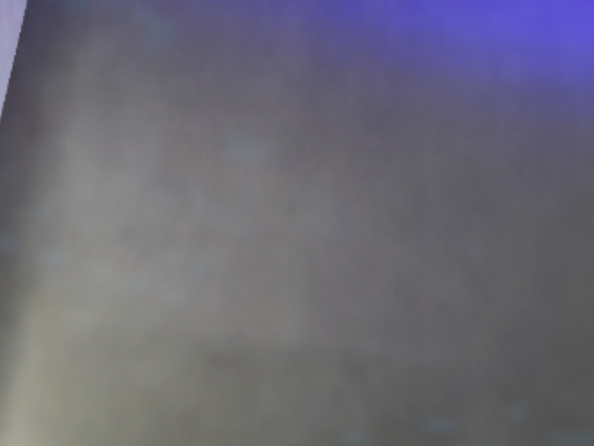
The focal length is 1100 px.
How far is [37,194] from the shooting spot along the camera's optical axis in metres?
0.16

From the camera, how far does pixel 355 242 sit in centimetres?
15.8

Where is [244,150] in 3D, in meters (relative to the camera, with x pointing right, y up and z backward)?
(-0.008, 0.011, -0.165)

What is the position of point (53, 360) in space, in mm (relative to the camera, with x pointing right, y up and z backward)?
(-33, -19, -151)

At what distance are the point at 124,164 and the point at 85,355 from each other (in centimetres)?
3.0

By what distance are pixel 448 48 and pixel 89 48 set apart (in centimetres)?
5.6

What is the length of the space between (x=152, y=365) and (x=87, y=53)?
53 millimetres

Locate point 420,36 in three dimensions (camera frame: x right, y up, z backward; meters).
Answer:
(0.019, 0.029, -0.173)

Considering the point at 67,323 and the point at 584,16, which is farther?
the point at 584,16

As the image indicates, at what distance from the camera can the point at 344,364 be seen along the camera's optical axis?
0.15 metres

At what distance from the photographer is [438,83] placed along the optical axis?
169mm

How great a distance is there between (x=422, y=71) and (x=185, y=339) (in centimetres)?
5.5

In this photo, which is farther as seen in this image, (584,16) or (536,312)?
(584,16)

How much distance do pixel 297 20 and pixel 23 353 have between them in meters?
0.07

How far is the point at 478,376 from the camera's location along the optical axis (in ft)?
0.49

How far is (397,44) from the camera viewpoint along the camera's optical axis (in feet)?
0.57

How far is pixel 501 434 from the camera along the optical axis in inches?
5.70

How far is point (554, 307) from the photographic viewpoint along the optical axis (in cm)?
15.3

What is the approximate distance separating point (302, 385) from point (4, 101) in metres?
0.06

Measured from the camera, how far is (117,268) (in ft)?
0.51
